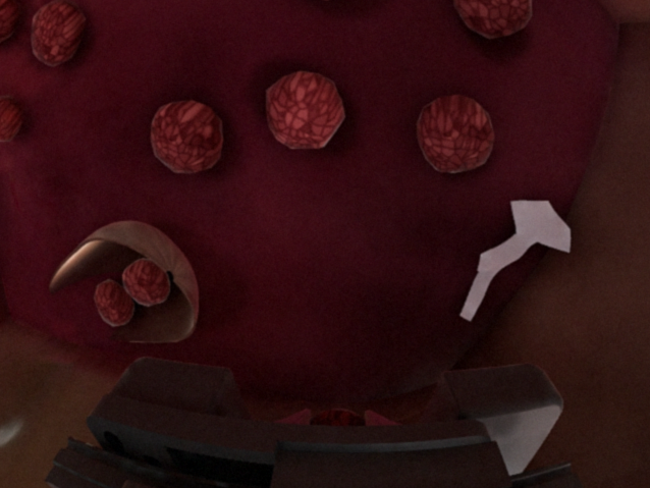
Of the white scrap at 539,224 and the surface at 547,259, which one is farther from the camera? Of the surface at 547,259 and the white scrap at 539,224, the more distant from the viewpoint is the surface at 547,259.
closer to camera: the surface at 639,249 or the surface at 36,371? In the comparison between the surface at 639,249 and the surface at 36,371, the closer to the camera is the surface at 639,249.
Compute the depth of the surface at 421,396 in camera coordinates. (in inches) The estimated depth of the surface at 421,396 from the camera is 8.4 inches.
